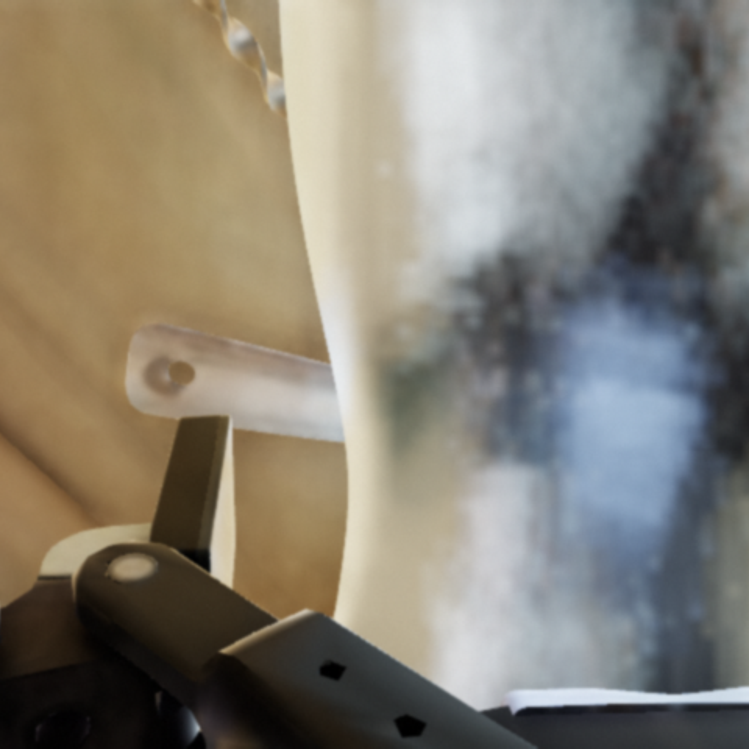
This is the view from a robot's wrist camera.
In the end effector's frame, what is the left/right and up/down move toward the bar spoon?
=> Move 3.9 centimetres to the left and 5.6 centimetres up to align with the bar spoon.
How far laterally do the gripper fingers have to travel to be aligned with the point at (24, 308)?
=> Approximately 7.9 centimetres to the left.
Within 2.4 centimetres, is the end effector aimed at the point at (255, 220)?
=> no
How far in front of the end effector tip, along its axis, is the bar spoon?
=> Roughly 2.0 centimetres.
What is the remaining forward travel for the fingers to reach the point at (24, 308)?
=> Approximately 2.5 centimetres.
alignment move for the point at (183, 177)?
=> Move 5.1 centimetres to the left and 3.6 centimetres up.
